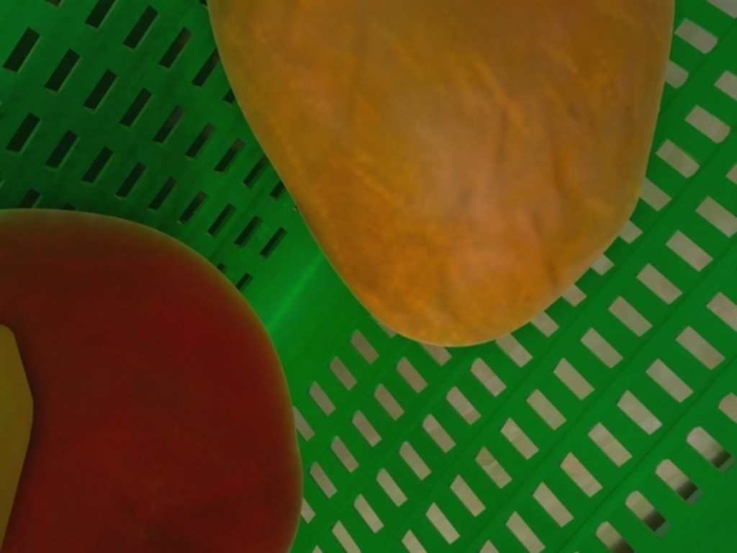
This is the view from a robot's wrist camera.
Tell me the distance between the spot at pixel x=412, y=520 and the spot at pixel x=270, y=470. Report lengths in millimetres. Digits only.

58

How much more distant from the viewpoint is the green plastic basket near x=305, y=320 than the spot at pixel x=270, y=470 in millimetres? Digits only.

71

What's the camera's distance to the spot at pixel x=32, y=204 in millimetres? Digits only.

151

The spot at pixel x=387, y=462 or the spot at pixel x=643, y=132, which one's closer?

spot at pixel x=643, y=132

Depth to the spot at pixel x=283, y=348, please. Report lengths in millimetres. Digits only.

189

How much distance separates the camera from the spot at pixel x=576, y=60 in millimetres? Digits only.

105

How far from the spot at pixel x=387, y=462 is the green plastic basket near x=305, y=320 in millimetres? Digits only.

35

